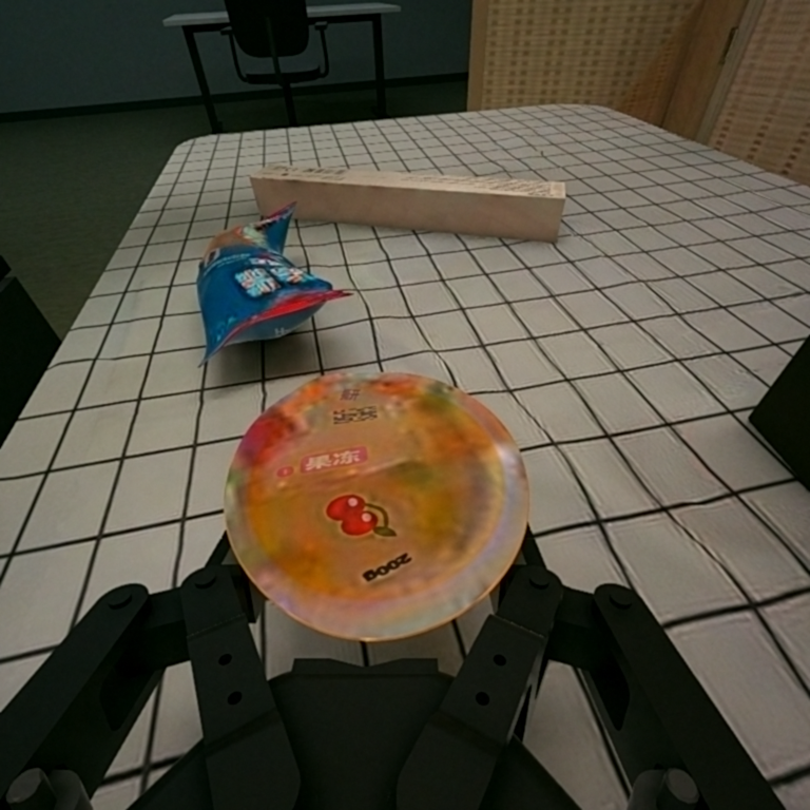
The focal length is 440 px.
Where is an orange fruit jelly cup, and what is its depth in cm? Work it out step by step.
Position in the image: (310, 490)
Edge pixels: (223, 506), (529, 506)
Span in the image = 529 - 223 = 306 px
Physical span ≈ 8.5 cm
Depth = focal length * physical span / span in the image = 440 * 8.5 / 306 = 12.2 cm
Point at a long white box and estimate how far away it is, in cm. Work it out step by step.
Position in the image: (387, 192)
Edge pixels: (251, 184), (563, 213)
Span in the image = sqrt((563 - 251)^2 + (213 - 184)^2) = 313 px
Physical span ≈ 31.3 cm
Depth = focal length * physical span / span in the image = 440 * 31.3 / 313 = 44.0 cm
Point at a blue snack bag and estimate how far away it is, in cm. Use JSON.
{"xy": [267, 289], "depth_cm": 27.4}
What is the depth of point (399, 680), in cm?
9.0
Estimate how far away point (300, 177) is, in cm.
44.9
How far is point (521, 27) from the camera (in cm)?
92.2
